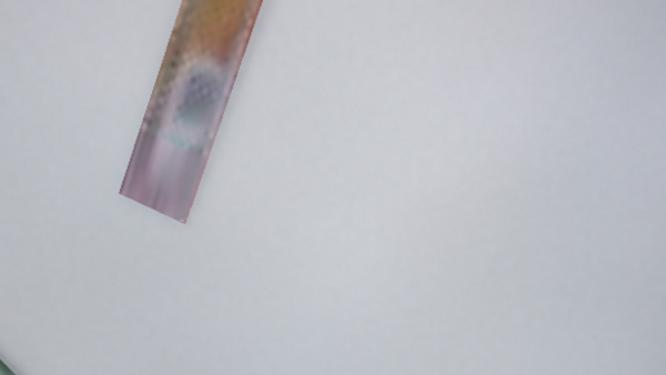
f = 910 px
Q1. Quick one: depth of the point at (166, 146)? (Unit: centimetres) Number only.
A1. 38.5

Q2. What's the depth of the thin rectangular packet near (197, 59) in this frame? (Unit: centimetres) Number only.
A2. 37.7

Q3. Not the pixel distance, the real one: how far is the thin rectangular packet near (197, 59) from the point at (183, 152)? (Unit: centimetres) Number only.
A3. 3.9

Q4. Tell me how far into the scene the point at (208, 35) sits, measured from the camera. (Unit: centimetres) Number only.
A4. 37.5

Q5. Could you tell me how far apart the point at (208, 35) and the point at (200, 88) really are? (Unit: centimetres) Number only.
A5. 2.2

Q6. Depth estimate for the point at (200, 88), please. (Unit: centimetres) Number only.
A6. 37.8

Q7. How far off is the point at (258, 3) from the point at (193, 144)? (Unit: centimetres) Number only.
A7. 6.5

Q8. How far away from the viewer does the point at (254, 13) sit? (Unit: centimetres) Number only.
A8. 37.1

